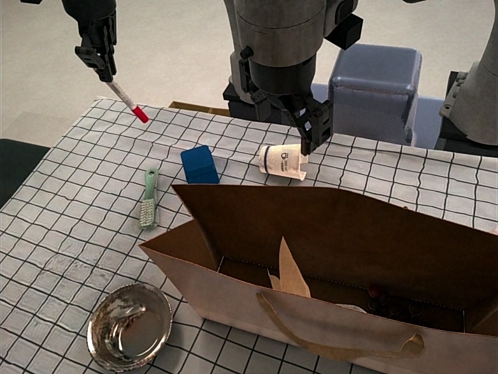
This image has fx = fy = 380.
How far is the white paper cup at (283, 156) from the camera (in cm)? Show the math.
Physical span ≈ 6.1 cm
Edges: (280, 175), (286, 144)
Span in pixels = √((286 − 280)² + (175 − 144)²) = 32 px
Depth = focal length × physical span ÷ span in pixels = 380 × 6.1 ÷ 32 = 72.4 cm
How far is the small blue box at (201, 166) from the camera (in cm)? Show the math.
Physical span ≈ 6.1 cm
Edges: (184, 171), (214, 163)
Span in pixels = √((214 − 184)² + (171 − 163)²) = 31 px
Depth = focal length × physical span ÷ span in pixels = 380 × 6.1 ÷ 31 = 74.8 cm
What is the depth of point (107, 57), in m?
0.638
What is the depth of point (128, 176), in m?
0.845
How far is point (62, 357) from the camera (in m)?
0.623
